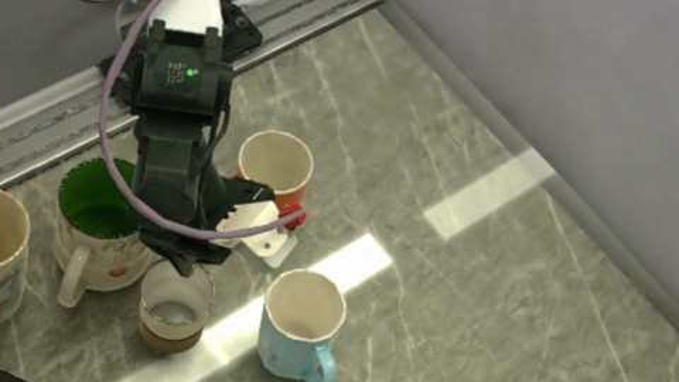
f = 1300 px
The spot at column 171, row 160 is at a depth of 1.11 meters.
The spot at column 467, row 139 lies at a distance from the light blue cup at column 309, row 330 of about 0.35 meters.
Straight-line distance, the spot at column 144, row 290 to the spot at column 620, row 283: 0.56 meters.
